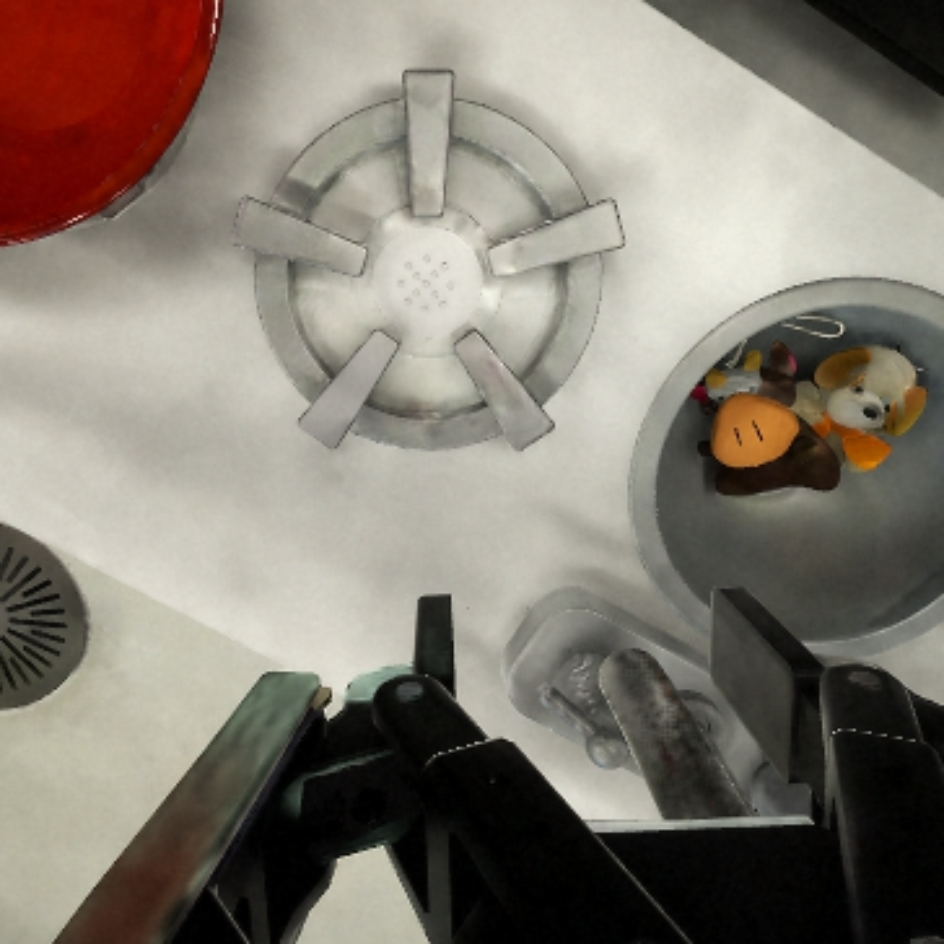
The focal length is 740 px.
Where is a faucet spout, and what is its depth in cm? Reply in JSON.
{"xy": [654, 743], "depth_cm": 19.1}
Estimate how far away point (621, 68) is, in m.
0.273
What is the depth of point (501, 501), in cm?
31.1
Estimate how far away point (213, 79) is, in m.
0.275
